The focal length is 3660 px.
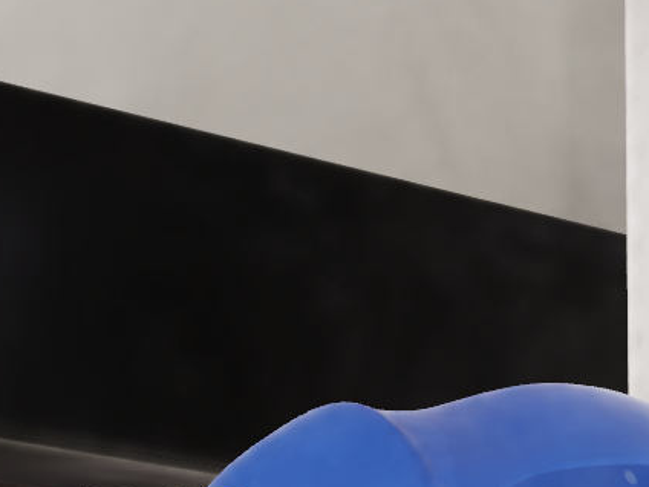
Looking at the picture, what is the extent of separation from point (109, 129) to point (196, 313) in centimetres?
4.6

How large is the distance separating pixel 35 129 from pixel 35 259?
0.029m

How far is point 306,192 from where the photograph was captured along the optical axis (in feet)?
2.776

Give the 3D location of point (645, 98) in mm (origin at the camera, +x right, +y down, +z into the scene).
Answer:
(51, -23, 580)

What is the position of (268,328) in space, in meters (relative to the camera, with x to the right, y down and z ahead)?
(-0.013, 0.019, 0.831)

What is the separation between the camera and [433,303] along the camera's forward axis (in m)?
0.869

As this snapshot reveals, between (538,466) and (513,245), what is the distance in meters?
0.401

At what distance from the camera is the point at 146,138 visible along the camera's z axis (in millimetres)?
815

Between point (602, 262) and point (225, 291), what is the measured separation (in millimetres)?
127

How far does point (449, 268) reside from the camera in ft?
2.868

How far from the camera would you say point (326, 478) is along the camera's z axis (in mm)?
476

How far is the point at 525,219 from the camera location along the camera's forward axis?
2.938 feet

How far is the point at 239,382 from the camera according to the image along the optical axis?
822 mm

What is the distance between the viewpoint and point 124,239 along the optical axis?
0.806 m

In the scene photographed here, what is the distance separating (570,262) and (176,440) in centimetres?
14.0

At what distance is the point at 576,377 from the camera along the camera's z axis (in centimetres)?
89.8

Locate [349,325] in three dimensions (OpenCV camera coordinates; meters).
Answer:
(0.006, 0.019, 0.848)

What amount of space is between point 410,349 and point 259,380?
5.0 cm
